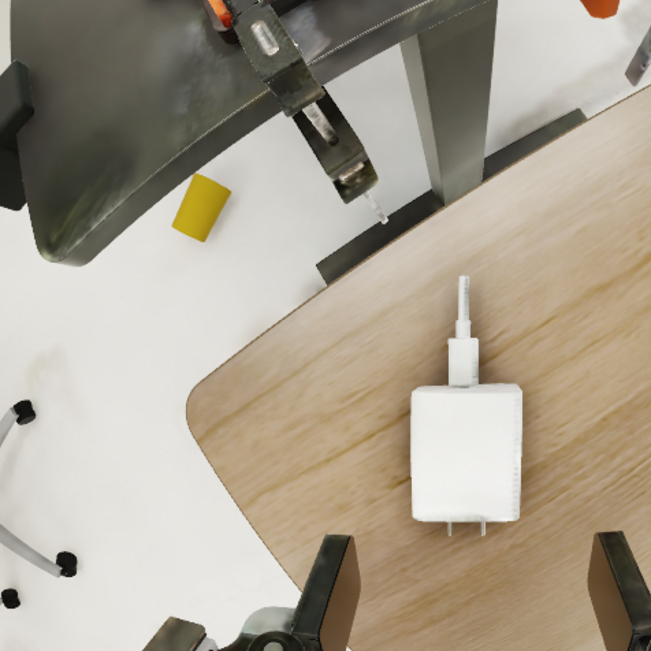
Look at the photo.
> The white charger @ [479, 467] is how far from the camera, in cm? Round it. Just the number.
16
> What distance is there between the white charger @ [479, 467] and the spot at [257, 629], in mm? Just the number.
96
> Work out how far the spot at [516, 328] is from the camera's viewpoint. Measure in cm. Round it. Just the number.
18
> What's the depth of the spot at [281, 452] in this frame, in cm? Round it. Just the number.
20
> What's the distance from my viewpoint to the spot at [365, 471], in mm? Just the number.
192
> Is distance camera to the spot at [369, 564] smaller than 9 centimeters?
no
